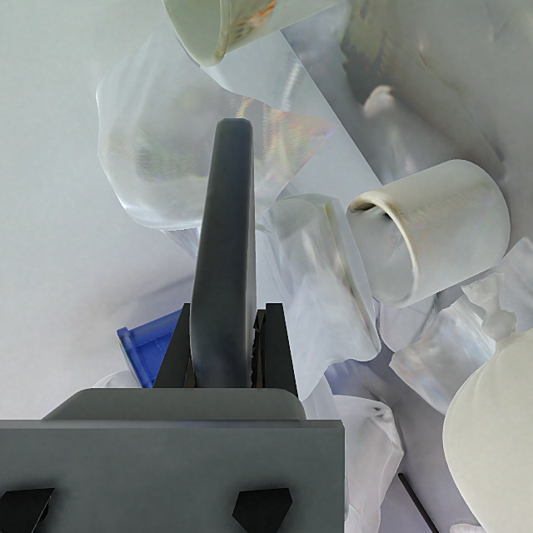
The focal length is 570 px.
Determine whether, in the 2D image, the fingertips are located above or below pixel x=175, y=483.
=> above
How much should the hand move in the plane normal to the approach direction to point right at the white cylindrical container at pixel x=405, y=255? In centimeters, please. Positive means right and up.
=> 12.6, -12.1
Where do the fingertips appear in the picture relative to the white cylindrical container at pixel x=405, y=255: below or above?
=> below
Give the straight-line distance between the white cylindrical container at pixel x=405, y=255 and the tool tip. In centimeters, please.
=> 36.2
